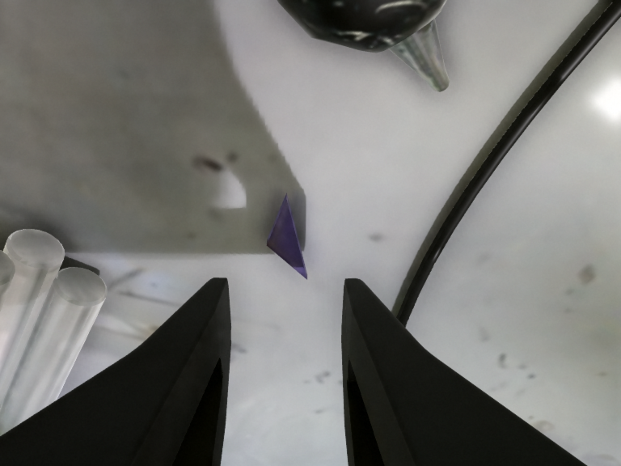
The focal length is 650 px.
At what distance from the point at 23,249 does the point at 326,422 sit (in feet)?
0.28

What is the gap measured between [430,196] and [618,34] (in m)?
0.04

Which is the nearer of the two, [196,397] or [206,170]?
[196,397]

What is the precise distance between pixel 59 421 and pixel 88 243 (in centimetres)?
7.3

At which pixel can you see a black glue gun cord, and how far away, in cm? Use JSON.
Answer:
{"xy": [480, 181], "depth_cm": 12.1}

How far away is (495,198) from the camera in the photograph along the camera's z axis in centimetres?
12.7

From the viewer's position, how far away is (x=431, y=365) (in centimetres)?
7.8

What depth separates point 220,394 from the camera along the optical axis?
0.11 meters

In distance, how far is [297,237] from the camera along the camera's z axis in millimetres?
129

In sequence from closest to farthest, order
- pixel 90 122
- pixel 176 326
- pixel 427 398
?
pixel 427 398, pixel 176 326, pixel 90 122

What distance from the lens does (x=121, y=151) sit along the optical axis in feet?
0.40

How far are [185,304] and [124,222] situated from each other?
38mm

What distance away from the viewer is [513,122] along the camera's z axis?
116 millimetres

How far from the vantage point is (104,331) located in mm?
146

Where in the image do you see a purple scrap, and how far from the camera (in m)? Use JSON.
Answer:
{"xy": [289, 243], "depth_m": 0.129}

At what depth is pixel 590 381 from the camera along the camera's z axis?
15.5 centimetres

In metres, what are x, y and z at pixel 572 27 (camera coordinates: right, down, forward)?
(0.043, -0.034, 0.108)

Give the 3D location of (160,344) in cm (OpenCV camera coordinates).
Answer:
(-1.9, 1.4, 8.4)

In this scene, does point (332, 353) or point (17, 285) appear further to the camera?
point (332, 353)
